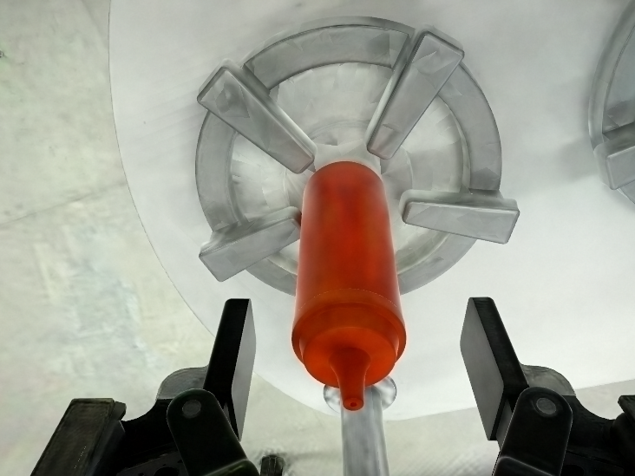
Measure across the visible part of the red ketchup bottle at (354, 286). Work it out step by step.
True size ≈ 3.3 cm
Endpoints: (296, 281), (399, 290)
Apparent size = √((399 - 296)² + (290 - 281)²) = 103 px
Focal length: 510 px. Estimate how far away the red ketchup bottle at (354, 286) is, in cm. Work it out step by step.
Depth = focal length × true size / apparent size = 510 × 3.3 / 103 = 16.3 cm
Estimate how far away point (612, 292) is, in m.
0.272
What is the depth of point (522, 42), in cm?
19.7
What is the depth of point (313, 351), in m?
0.147
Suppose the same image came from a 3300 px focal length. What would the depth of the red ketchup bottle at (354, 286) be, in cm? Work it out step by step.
Depth = focal length × true size / apparent size = 3300 × 3.3 / 103 = 105.7 cm
